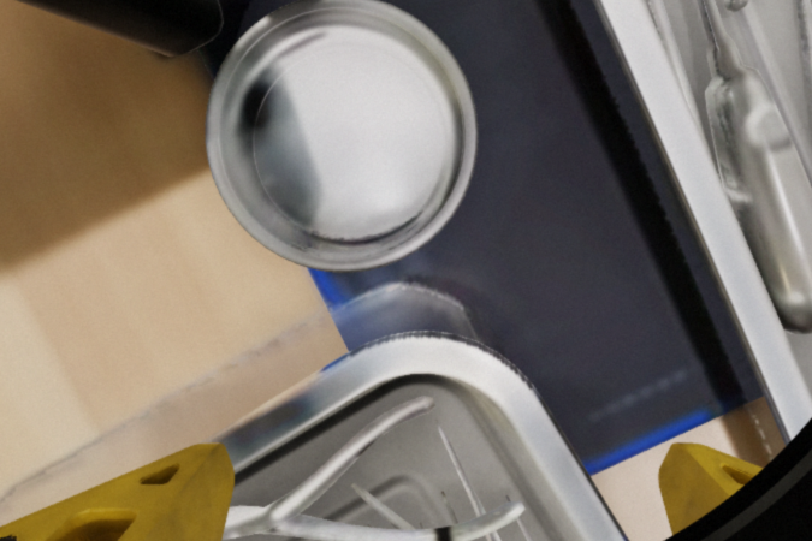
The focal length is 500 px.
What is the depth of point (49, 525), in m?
0.08
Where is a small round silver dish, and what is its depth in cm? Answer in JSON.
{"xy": [366, 112], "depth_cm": 16.8}
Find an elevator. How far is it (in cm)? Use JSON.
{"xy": [734, 99], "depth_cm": 15.5}
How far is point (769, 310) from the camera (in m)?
0.15
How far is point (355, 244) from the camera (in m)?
0.17
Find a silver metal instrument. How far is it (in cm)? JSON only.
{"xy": [249, 521], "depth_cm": 17.3}
